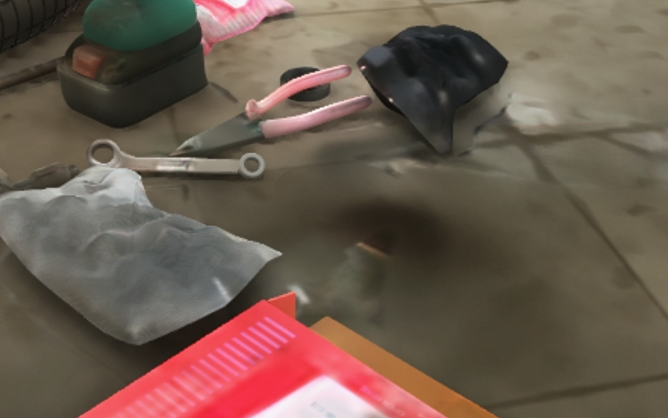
Operator: Judge whether the small silver spanner at (221, 165) lies more than 50 cm away from the camera.
Robot: Yes.
Operator: What is the distance between the camera and the black rag at (426, 73), in centimeters?
Robot: 88.0 cm.
Operator: Between the plastic bag at (117, 270) and pixel (258, 173), what's the distance, in centimeters?
Robot: 17.6 cm.
Operator: Is it more than 200 cm from the camera to the pink handled pliers at (234, 127)?
Robot: No.
Operator: 100 cm — is the green cordless drill at (149, 17) closer than that to the camera?
Robot: Yes.
Operator: Let me know the depth of the plastic bag at (117, 270). In centimeters, please.
Robot: 65.4 cm.
